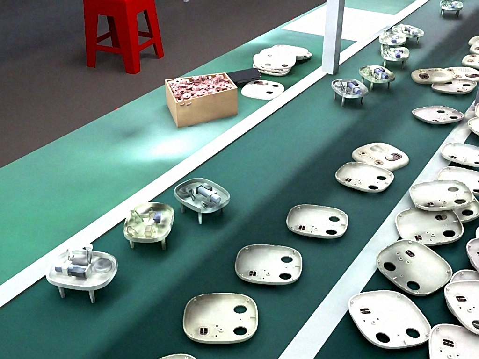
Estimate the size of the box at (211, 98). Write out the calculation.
Physical size ≈ 18.3 cm
Opposite edges: (167, 104), (237, 96)
Size in the image = √((237 - 167)² + (104 - 96)²) = 70 px
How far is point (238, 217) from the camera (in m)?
1.041
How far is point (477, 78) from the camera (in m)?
1.570
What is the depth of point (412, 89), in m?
1.534
